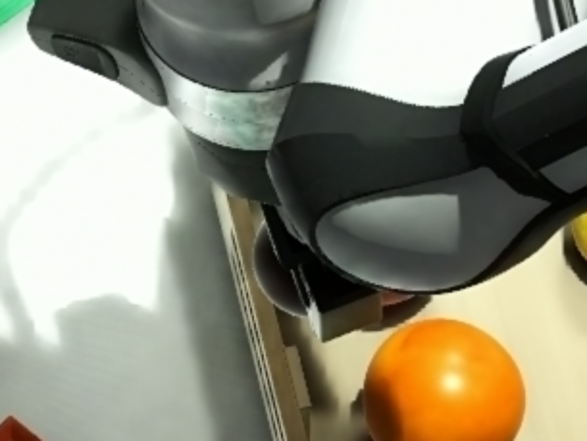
* **depth at the point at (464, 29) (m):** 1.64
* **depth at the orange ball at pixel (441, 413) (m):** 2.05
* **depth at the point at (25, 411) (m):** 2.13
